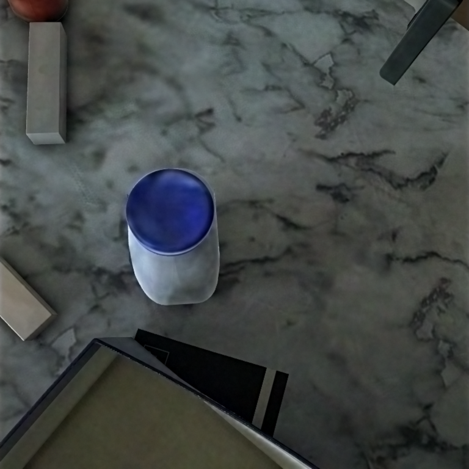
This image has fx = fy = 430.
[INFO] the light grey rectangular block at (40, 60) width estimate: 0.028 m
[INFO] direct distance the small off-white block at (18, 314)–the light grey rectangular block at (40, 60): 0.189 m
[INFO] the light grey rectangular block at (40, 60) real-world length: 0.097 m
